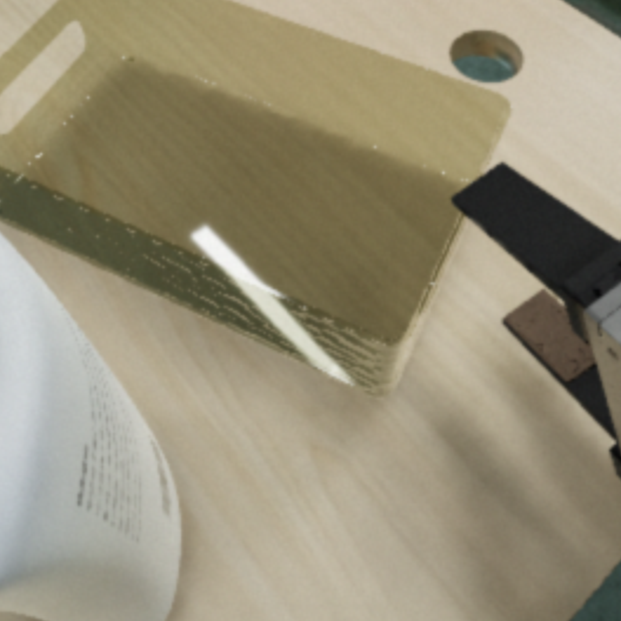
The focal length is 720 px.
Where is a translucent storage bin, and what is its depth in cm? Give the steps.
Location: (356, 243)
Edges: (4, 53), (455, 254)
Size in the image = sqrt((455 - 4)^2 + (254 - 53)^2) = 494 px
Real size ≈ 27.3 cm
Depth = focal length * real size / size in the image = 720 * 27.3 / 494 = 39.8 cm
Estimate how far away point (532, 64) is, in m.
0.49
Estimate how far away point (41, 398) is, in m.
0.17
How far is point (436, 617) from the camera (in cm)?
31.1
